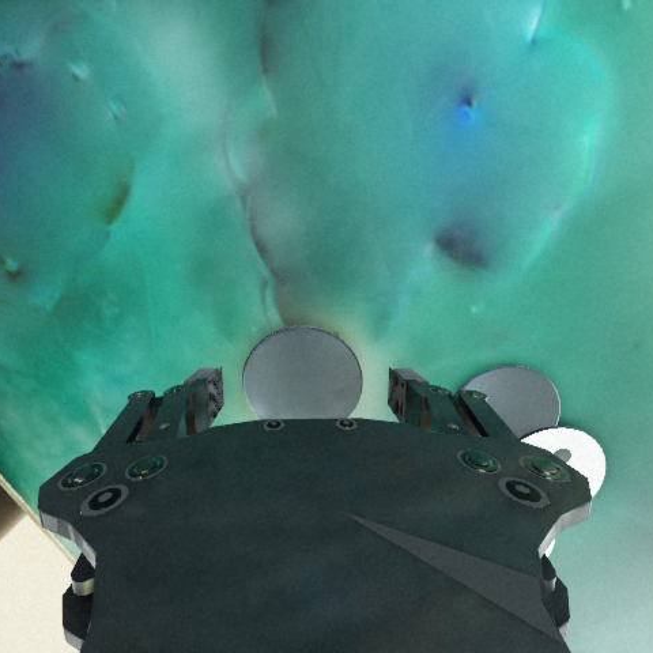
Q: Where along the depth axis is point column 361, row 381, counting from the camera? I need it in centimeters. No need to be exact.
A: 15 centimeters
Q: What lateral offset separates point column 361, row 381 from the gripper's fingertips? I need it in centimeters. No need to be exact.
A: 3 centimeters to the right
